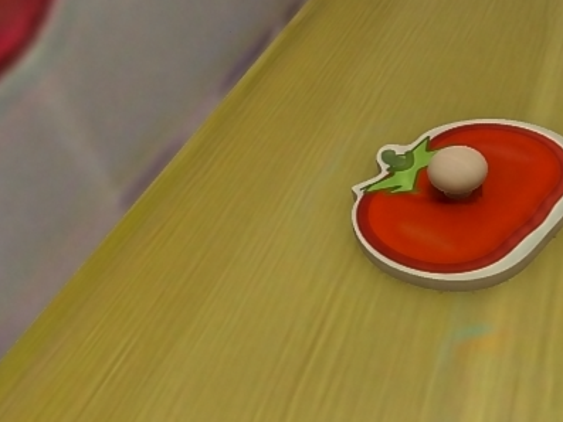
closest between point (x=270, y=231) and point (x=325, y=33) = point (x=270, y=231)
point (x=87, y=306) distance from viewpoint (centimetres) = 15.1
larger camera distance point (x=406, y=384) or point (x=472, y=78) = point (x=472, y=78)
